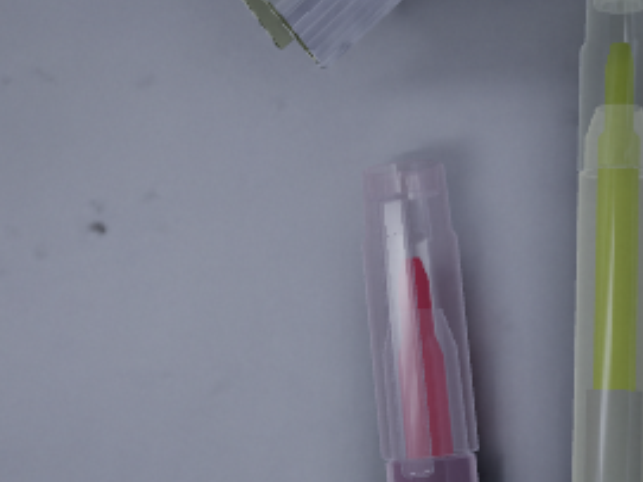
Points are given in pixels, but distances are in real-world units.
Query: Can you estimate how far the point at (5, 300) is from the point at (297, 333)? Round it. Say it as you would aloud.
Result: four centimetres
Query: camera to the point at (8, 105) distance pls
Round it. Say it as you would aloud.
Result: twenty centimetres
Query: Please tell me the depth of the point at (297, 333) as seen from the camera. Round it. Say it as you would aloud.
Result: nineteen centimetres
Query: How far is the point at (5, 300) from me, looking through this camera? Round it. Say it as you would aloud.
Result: twenty centimetres
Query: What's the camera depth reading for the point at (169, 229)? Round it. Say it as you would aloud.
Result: nineteen centimetres
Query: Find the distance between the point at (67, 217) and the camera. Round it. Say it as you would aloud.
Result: twenty centimetres
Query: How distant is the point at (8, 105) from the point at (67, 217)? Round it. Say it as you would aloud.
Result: two centimetres
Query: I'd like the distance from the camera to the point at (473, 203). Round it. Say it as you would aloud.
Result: nineteen centimetres
